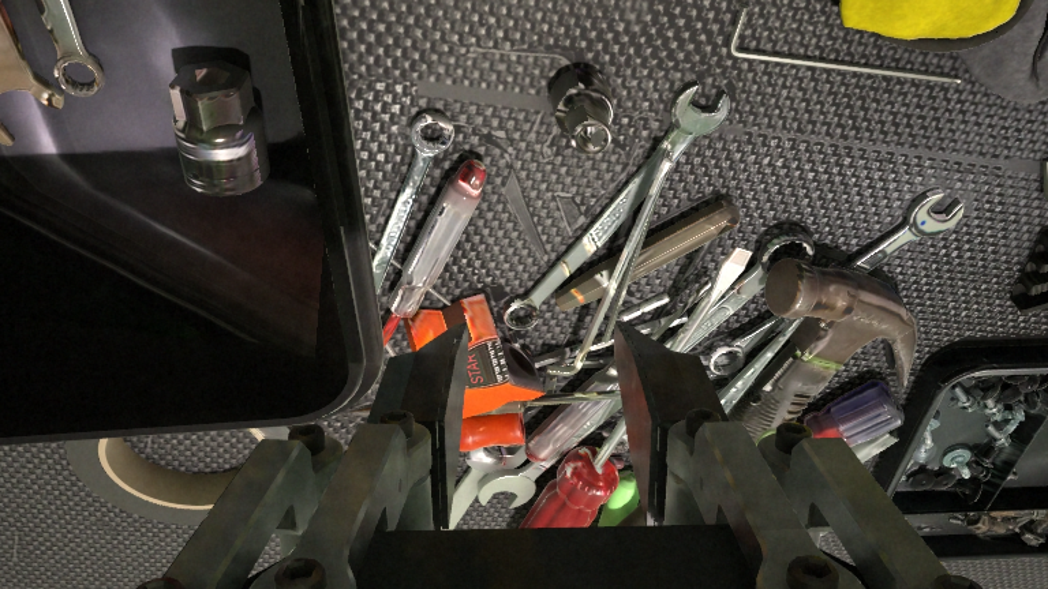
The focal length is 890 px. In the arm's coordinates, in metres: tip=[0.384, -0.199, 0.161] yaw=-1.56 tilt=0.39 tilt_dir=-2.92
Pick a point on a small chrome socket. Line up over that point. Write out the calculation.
Small chrome socket: pixel (580, 97)
Where the gripper would land: (496, 31)
Gap right in the image ≈ 0.029 m
Gap up in the image ≈ -0.018 m
Image right, in the arm's axes = (cos(yaw), sin(yaw)) = (cos(-1.56), sin(-1.56)) = (0.011, -1.000)
Image up, in the arm's axes = (-sin(yaw), cos(yaw)) = (1.000, 0.011)
Move = gap right · image right + gap up · image up = 0.029 · (0.011, -1.000) + (-0.018) · (1.000, 0.011) = (-0.018, -0.029) m
New position = tip + move = (0.384, -0.199) + (-0.018, -0.029) = (0.366, -0.228) m
Distance to move = √((-0.018)² + (-0.029)²) = 0.034 m
Already lined up (within 0.02 m)? 0.034 ≥ 0.02, so no
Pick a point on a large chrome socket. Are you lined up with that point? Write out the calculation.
Large chrome socket: pixel (214, 101)
Where the gripper would land: (496, 31)
Gap right in the image ≈ -0.095 m
Gap up in the image ≈ -0.006 m
Image right, in the arm's axes = (cos(yaw), sin(yaw)) = (cos(-1.56), sin(-1.56)) = (0.011, -1.000)
Image up, in the arm's axes = (-sin(yaw), cos(yaw)) = (1.000, 0.011)
Move = gap right · image right + gap up · image up = -0.095 · (0.011, -1.000) + (-0.006) · (1.000, 0.011) = (-0.007, 0.095) m
New position = tip + move = (0.384, -0.199) + (-0.007, 0.095) = (0.377, -0.104) m
Distance to move = √((-0.007)² + 0.095²) = 0.095 m
Lined up (within 0.02 m)? 0.095 ≥ 0.02, so no
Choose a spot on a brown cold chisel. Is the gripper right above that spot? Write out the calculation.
Brown cold chisel: pixel (728, 213)
Where the gripper would land: (496, 31)
Gap right in the image ≈ 0.093 m
Gap up in the image ≈ -0.078 m
Image right, in the arm's axes = (cos(yaw), sin(yaw)) = (cos(-1.56), sin(-1.56)) = (0.011, -1.000)
Image up, in the arm's axes = (-sin(yaw), cos(yaw)) = (1.000, 0.011)
Move = gap right · image right + gap up · image up = 0.093 · (0.011, -1.000) + (-0.078) · (1.000, 0.011) = (-0.077, -0.094) m
New position = tip + move = (0.384, -0.199) + (-0.077, -0.094) = (0.307, -0.293) m
Distance to move = √((-0.077)² + (-0.094)²) = 0.122 m
Lined up (within 0.02 m)? 0.122 ≥ 0.02, so no
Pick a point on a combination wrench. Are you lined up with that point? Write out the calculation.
Combination wrench: pixel (681, 119)
Where the gripper would land: (496, 31)
Gap right in the image ≈ 0.070 m
Gap up in the image ≈ -0.037 m
Image right, in the arm's axes = (cos(yaw), sin(yaw)) = (cos(-1.56), sin(-1.56)) = (0.011, -1.000)
Image up, in the arm's axes = (-sin(yaw), cos(yaw)) = (1.000, 0.011)
Move = gap right · image right + gap up · image up = 0.070 · (0.011, -1.000) + (-0.037) · (1.000, 0.011) = (-0.036, -0.070) m
New position = tip + move = (0.384, -0.199) + (-0.036, -0.070) = (0.348, -0.269) m
Distance to move = √((-0.036)² + (-0.070)²) = 0.079 m
Lined up (within 0.02 m)? 0.079 ≥ 0.02, so no
